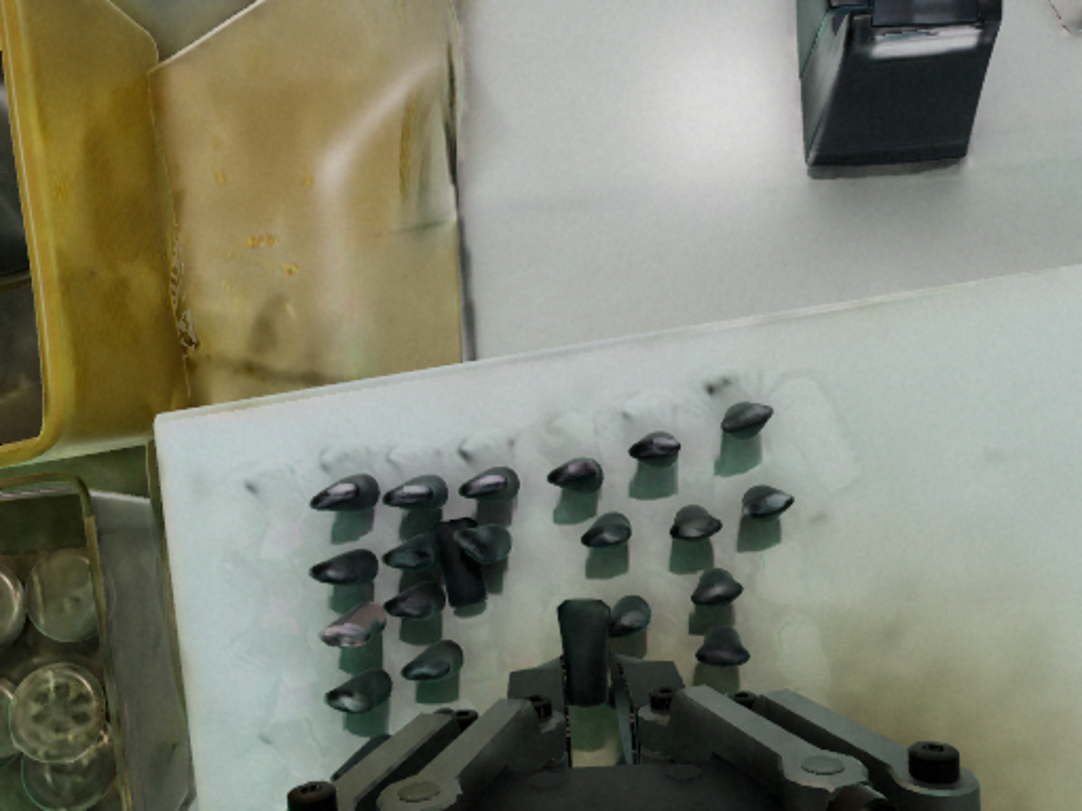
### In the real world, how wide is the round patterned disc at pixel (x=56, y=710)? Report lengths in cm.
Close to 4 centimeters.

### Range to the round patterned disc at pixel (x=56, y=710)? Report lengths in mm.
Somewhere near 361 millimeters.

